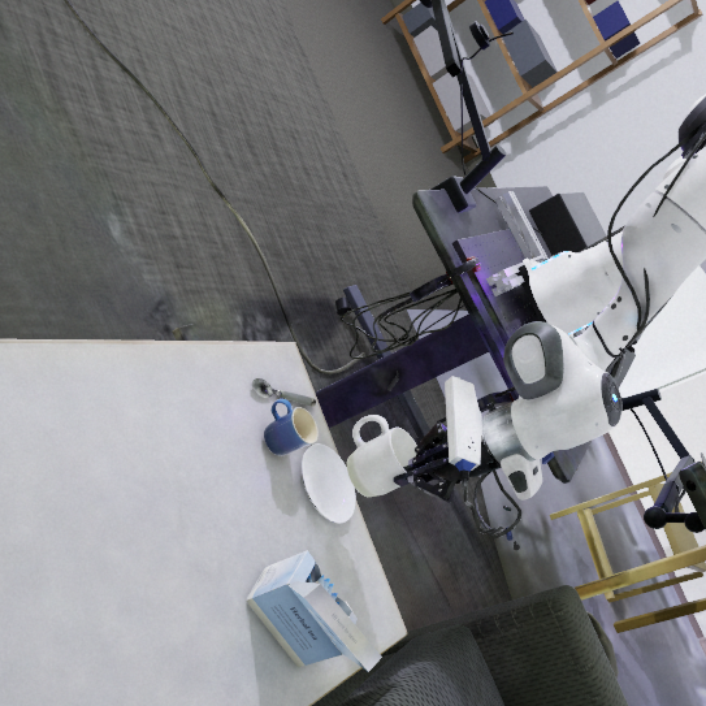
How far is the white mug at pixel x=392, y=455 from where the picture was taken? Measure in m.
1.16 metres.
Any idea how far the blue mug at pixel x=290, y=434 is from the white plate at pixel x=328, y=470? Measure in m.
0.16 metres.
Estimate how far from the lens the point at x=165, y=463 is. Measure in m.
1.02 metres.
